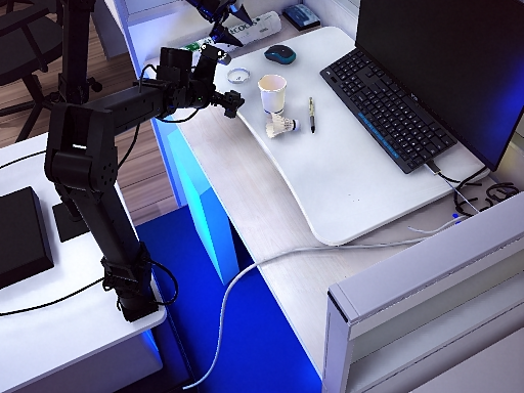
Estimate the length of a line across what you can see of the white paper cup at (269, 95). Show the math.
True size: about 5.8 cm
Opposite edges: (261, 95), (284, 95)
Size in pixels = 284 - 261 = 23 px
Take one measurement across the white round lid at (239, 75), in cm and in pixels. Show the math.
True size: about 6.7 cm
Opposite edges: (226, 75), (249, 75)
Size in pixels = 249 - 226 = 23 px
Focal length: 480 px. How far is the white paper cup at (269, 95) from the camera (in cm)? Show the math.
Depth = focal length * true size / size in pixels = 480 * 5.8 / 23 = 121.0 cm
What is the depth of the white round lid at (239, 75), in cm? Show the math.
Depth = focal length * true size / size in pixels = 480 * 6.7 / 23 = 139.8 cm
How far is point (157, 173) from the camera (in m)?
2.271
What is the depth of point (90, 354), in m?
0.943
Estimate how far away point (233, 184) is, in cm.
119.0
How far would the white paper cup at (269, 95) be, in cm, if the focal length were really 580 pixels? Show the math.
Depth = focal length * true size / size in pixels = 580 * 5.8 / 23 = 146.3 cm
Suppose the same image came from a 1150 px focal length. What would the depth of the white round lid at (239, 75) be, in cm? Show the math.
Depth = focal length * true size / size in pixels = 1150 * 6.7 / 23 = 335.0 cm
